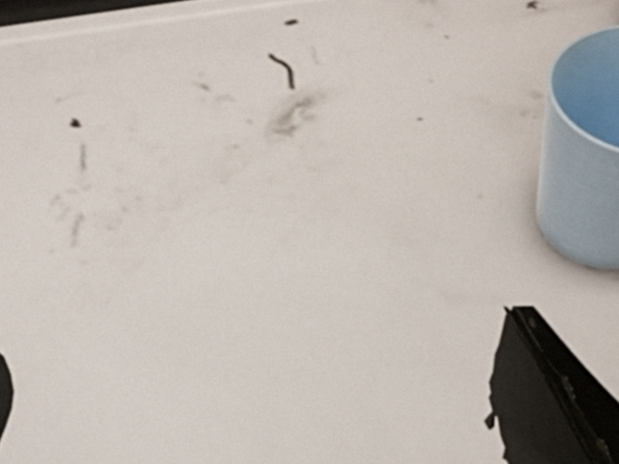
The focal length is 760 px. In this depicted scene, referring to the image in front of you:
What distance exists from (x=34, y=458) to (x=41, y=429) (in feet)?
0.042

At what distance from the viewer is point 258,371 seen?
0.323 meters

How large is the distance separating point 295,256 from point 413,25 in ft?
0.590

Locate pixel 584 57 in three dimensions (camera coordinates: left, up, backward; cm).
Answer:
(-11.4, 7.2, -32.3)

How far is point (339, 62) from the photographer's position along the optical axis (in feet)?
1.454

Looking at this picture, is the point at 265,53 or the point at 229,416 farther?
the point at 265,53

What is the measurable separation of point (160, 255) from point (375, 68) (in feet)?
0.551

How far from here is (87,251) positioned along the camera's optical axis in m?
0.371

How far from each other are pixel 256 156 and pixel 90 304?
11.7cm

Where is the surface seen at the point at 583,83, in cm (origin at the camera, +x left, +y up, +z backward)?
(-11.7, 6.3, -33.3)

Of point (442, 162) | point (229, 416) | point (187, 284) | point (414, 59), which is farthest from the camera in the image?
point (414, 59)

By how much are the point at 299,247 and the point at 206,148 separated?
8.6 cm

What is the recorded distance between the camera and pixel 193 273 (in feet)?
1.175

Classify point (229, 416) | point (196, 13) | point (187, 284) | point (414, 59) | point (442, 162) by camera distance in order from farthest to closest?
point (196, 13)
point (414, 59)
point (442, 162)
point (187, 284)
point (229, 416)

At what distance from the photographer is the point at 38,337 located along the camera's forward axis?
34.2 cm

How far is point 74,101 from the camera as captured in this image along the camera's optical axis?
17.34 inches

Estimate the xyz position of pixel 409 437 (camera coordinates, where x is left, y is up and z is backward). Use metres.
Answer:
(-0.040, -0.082, -0.301)

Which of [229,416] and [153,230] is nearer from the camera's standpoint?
[229,416]

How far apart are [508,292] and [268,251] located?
112 mm

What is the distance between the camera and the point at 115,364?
330mm

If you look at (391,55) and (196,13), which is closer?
(391,55)

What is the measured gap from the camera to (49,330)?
344mm

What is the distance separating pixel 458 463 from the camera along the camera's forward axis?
0.293m
